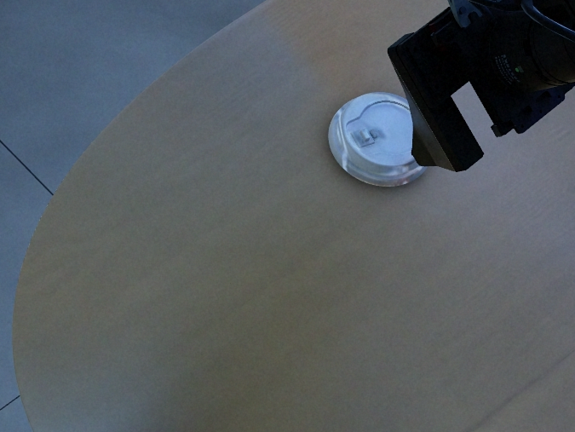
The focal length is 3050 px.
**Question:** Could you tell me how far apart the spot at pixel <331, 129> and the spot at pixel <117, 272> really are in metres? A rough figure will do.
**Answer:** roughly 0.2 m

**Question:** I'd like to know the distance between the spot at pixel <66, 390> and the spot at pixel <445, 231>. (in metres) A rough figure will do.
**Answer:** Roughly 0.3 m in a straight line.

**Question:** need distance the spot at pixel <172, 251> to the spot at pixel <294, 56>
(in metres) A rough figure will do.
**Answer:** Close to 0.2 m.

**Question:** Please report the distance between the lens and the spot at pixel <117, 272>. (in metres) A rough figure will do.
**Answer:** Maybe 2.2 m.

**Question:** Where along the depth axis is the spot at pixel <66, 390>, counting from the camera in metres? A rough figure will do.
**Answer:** Looks like 2.2 m.

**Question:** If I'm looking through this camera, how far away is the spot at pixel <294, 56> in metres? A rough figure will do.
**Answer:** I'd say 2.4 m.

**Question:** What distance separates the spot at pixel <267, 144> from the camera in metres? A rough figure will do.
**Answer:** The spot at pixel <267, 144> sits about 2.3 m away.

